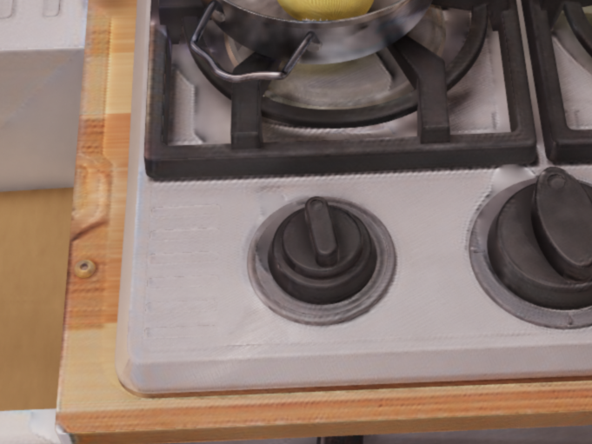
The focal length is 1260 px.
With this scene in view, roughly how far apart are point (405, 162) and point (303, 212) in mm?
46

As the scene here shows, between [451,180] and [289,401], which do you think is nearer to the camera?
[289,401]

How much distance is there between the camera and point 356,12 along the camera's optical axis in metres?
0.431

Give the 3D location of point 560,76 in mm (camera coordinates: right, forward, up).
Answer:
(97, 458, 53)

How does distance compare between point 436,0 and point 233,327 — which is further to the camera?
point 436,0

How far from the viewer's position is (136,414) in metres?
0.402

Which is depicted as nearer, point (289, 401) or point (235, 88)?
point (289, 401)

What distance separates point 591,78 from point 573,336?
0.355 feet

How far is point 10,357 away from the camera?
51.8cm

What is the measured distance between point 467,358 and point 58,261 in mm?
215

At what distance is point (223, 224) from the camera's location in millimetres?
427

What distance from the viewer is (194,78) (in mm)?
463

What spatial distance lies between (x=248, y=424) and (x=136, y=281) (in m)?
0.061

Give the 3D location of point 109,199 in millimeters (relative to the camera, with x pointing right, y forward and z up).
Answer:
(-66, 449, 8)

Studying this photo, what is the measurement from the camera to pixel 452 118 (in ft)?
1.473

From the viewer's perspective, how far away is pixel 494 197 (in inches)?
16.81

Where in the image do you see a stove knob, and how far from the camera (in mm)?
(580, 228), 395 mm

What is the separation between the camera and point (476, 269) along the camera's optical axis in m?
0.411
